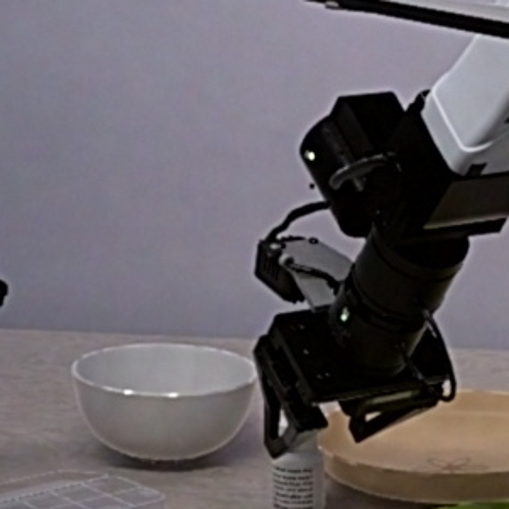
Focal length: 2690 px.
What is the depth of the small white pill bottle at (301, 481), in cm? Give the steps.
True span ~ 3.3 cm
Edges: (272, 481), (324, 481)
Apparent span = 324 - 272 = 52 px
Distance = focal length * true span / apparent span = 2690 * 3.3 / 52 = 170.7 cm
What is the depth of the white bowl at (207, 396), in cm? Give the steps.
True span ~ 11.8 cm
Edges: (77, 403), (251, 403)
Apparent span = 251 - 77 = 174 px
Distance = focal length * true span / apparent span = 2690 * 11.8 / 174 = 182.4 cm
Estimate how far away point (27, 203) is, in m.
2.247
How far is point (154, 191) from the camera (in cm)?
222.4
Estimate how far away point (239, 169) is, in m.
2.206
